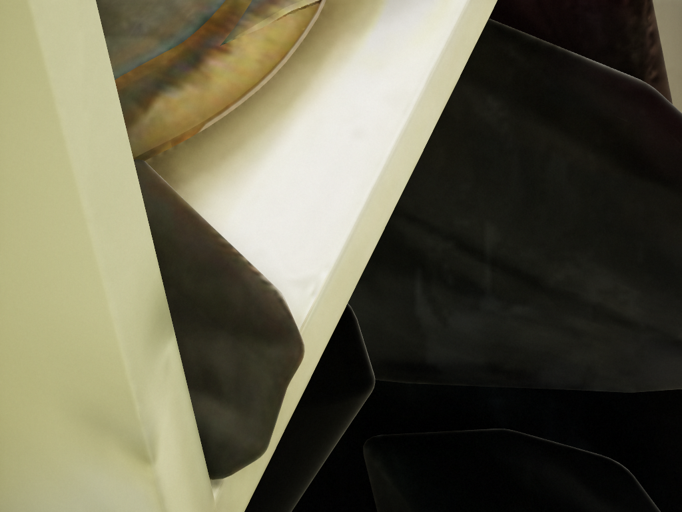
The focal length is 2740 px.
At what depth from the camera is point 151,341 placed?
52.0 centimetres

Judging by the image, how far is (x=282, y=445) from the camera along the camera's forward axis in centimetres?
78.0

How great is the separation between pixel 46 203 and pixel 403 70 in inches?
7.45

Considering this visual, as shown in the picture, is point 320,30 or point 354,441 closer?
point 320,30

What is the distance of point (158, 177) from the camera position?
2.008 ft

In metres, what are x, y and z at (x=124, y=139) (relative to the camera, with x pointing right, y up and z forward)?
(-0.039, 0.021, 0.487)

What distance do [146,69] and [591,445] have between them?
0.46m

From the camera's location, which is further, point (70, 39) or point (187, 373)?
point (187, 373)

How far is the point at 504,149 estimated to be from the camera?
0.85 m

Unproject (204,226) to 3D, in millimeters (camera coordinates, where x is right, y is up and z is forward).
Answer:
(-30, 7, 604)

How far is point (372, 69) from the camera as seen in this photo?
0.66m

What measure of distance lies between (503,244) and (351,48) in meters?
0.23

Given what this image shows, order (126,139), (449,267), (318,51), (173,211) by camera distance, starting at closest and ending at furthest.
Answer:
1. (126,139)
2. (173,211)
3. (318,51)
4. (449,267)

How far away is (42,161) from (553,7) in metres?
0.67

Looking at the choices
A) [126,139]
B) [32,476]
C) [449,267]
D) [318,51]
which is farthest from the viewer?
[449,267]

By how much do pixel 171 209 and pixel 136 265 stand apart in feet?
0.33

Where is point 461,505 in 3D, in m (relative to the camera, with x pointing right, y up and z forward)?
(0.041, -0.085, 0.930)

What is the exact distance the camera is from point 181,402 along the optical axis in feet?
1.78

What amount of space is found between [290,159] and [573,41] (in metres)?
0.52

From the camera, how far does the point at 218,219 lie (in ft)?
2.06

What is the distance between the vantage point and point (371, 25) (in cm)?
66.5

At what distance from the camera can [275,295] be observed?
59.5 centimetres
